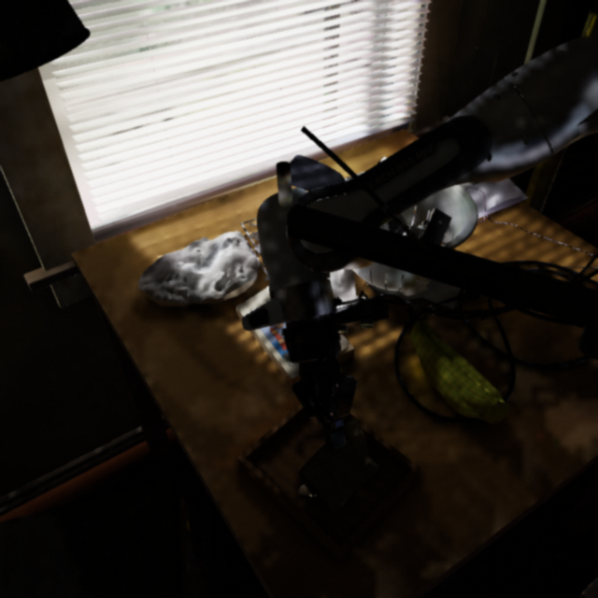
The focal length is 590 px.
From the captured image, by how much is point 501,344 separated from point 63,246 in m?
0.885

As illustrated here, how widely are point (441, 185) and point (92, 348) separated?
107.1 cm

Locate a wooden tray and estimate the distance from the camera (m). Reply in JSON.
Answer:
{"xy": [357, 535], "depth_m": 0.769}

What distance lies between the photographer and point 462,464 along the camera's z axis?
866mm

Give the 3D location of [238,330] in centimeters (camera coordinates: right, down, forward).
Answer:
(-10.9, 5.7, 106.5)

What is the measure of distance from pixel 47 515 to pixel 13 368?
414mm

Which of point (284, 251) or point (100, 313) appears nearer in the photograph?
point (284, 251)

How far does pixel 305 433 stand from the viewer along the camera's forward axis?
0.900 metres

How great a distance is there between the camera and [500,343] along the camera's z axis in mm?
1030

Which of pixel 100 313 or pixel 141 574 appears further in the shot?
pixel 100 313

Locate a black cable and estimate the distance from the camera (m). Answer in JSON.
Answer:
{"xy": [512, 378], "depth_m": 0.951}

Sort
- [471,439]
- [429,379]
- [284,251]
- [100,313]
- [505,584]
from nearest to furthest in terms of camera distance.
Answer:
[284,251], [471,439], [429,379], [100,313], [505,584]

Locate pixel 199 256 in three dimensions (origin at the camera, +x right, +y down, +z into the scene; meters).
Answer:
(-0.192, -0.082, 1.140)

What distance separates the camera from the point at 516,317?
1.074 metres

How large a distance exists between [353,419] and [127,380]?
794mm

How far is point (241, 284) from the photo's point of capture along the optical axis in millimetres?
1096

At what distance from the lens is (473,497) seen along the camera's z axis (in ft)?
2.722

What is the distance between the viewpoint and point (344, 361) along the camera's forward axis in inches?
39.67

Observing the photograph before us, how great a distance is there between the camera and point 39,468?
5.268 ft
